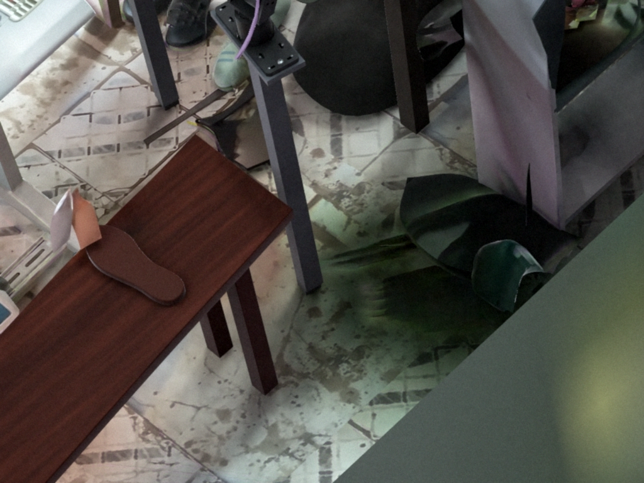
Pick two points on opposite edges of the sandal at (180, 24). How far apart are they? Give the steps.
Physical size ≈ 9.7 cm
Opposite edges: (166, 23), (206, 26)
Apparent size = √((206 − 166)² + (26 − 23)²) = 40 px
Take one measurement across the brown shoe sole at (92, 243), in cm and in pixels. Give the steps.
Physical size ≈ 26.5 cm
Opposite edges: (55, 210), (158, 303)
Apparent size = √((158 − 55)² + (303 − 210)²) = 139 px
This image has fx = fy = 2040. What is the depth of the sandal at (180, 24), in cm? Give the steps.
Depth = focal length × physical size / apparent size = 2040 × 9.7 / 40 = 494.7 cm
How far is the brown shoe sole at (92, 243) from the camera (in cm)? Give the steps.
Depth = focal length × physical size / apparent size = 2040 × 26.5 / 139 = 388.9 cm
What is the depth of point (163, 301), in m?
3.790
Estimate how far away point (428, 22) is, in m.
4.044
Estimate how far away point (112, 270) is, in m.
3.827
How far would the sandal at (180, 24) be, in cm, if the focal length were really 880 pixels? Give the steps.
Depth = focal length × physical size / apparent size = 880 × 9.7 / 40 = 213.4 cm
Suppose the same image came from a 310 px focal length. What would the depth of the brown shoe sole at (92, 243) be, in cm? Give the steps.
Depth = focal length × physical size / apparent size = 310 × 26.5 / 139 = 59.1 cm
